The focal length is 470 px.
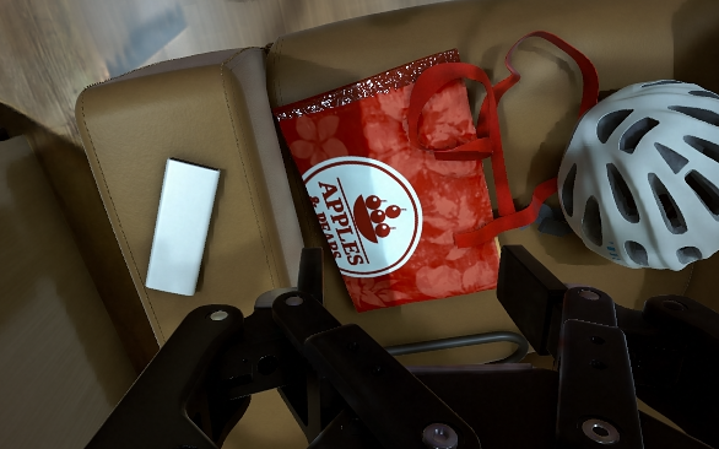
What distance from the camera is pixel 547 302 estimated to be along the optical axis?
133 millimetres

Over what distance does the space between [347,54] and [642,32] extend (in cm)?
33.8

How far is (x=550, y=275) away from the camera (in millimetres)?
142

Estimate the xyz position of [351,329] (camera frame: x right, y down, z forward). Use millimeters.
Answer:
(-2, 22, 99)

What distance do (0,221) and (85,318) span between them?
0.28m

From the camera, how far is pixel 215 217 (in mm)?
310

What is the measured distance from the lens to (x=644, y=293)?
0.70 m

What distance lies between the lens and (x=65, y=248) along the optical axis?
3.168ft

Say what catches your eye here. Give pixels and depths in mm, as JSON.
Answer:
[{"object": "red bag", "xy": [392, 180], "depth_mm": 525}, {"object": "white rectangular block", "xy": [174, 255], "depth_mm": 306}, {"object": "white bike helmet", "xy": [589, 196], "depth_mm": 512}]

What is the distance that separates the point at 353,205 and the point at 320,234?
0.258 feet

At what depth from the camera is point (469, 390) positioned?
0.301 feet

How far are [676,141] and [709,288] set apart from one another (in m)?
0.34

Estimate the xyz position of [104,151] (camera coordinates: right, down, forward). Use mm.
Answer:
(-159, -46, 287)

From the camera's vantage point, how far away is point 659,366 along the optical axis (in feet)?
0.40

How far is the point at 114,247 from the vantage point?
101.9 cm

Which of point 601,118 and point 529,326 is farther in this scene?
point 601,118

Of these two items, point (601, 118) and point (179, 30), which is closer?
point (601, 118)

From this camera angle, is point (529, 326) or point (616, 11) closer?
point (529, 326)
